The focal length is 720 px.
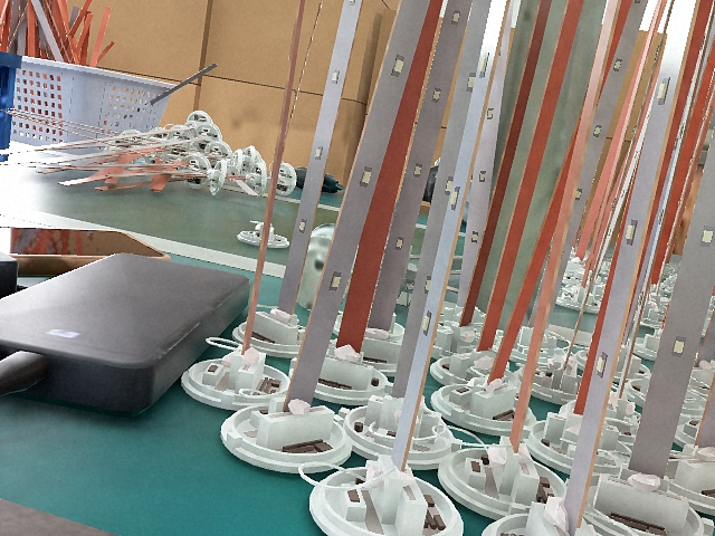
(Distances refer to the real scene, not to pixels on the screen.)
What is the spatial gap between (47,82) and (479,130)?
3.144 feet

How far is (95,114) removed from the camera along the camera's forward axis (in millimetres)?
995

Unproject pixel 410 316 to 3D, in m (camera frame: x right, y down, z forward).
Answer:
(0.018, 0.016, 0.241)

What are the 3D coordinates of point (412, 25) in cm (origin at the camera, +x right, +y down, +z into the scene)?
(1.6, -6.9, 20.6)

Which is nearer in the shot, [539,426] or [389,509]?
[389,509]

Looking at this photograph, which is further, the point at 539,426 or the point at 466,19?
the point at 466,19

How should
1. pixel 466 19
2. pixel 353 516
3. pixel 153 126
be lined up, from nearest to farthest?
pixel 353 516
pixel 466 19
pixel 153 126

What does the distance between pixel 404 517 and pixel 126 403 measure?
0.313 feet

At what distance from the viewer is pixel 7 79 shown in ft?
2.503

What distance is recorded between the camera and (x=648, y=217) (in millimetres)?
165

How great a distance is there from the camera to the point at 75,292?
0.949 feet

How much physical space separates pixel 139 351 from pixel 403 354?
0.087 meters

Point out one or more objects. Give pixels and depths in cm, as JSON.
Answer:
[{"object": "black power bank", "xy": [111, 365], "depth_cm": 22.2}]

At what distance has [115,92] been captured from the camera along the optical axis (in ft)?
3.306

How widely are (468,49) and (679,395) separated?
0.123 meters

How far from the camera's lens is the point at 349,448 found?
0.229 meters

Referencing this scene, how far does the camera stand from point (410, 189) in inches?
12.46

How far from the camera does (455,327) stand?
357 mm
